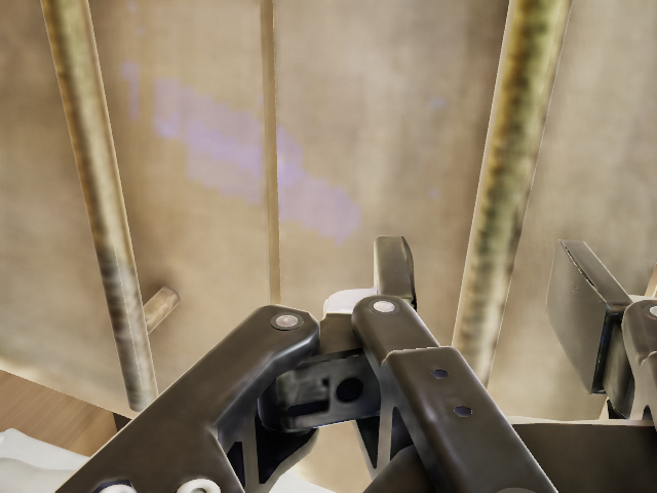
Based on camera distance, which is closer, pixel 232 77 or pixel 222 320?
pixel 232 77

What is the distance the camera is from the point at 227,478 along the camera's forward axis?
0.083 metres

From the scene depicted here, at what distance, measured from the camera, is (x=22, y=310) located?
0.312 meters

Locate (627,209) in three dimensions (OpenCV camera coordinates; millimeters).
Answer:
(79, -10, 173)

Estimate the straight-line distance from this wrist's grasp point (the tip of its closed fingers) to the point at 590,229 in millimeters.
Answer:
37

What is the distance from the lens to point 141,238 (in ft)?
0.829

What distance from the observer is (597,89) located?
16.0 centimetres

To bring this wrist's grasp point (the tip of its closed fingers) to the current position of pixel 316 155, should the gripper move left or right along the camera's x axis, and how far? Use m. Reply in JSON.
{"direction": "left", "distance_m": 0.042}

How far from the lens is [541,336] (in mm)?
204

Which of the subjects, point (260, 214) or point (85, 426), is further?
point (85, 426)

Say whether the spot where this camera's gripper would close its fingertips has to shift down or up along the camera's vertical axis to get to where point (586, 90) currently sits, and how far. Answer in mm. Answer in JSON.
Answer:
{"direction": "up", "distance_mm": 44}

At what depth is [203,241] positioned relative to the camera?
240 millimetres

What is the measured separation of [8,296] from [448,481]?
0.937 ft

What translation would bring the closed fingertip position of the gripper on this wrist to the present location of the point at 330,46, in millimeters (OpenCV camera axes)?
(-38, -61, 11)

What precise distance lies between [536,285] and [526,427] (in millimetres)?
105

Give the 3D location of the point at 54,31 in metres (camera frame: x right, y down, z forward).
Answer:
(-0.073, -0.057, 0.175)

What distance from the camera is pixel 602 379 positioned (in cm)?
13.7

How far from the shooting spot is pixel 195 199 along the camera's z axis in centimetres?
23.1

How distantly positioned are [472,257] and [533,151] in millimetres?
31

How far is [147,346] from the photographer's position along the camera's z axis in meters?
0.244

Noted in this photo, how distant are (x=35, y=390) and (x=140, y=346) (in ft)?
3.336

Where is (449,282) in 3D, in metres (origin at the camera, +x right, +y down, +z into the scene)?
(0.038, 0.012, 0.208)

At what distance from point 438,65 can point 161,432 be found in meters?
0.122

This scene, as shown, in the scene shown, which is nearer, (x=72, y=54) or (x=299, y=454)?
(x=299, y=454)

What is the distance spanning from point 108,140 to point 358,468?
0.167 meters

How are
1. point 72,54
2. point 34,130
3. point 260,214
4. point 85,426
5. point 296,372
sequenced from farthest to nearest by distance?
point 85,426 → point 34,130 → point 260,214 → point 72,54 → point 296,372

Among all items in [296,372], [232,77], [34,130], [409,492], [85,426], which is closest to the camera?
[409,492]
